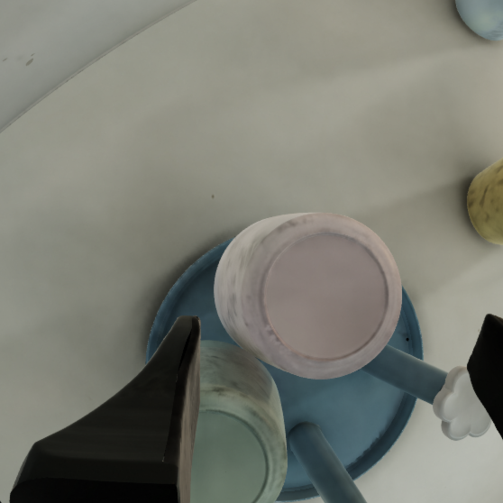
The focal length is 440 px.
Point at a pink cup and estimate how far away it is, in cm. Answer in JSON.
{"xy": [301, 305], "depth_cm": 14.3}
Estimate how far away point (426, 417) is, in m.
0.289
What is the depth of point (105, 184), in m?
0.276
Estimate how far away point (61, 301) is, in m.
0.277
